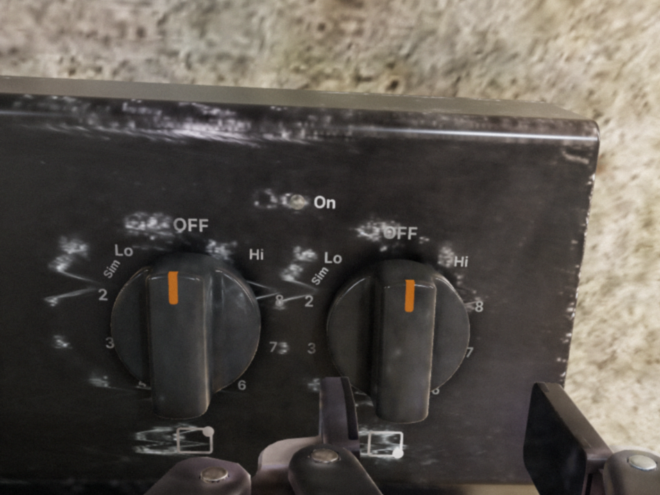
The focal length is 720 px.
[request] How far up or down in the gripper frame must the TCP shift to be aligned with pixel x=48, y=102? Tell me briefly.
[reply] 7.2 cm up relative to the gripper axis.
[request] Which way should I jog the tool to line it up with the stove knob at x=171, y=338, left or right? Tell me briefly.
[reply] Left, I think.
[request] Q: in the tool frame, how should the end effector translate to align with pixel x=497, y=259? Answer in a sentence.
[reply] Correction is 3.7 cm to the right and 1.7 cm up.
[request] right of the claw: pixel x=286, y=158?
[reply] no
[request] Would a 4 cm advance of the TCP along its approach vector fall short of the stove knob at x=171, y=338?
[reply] yes
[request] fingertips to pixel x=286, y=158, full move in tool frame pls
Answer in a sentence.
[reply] Using the gripper's own axes, the move from the fingertips to pixel x=286, y=158 is 3.8 cm to the left, 5.3 cm up and 9.1 cm forward.
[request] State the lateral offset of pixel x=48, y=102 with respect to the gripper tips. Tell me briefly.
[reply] Approximately 11.6 cm to the left.
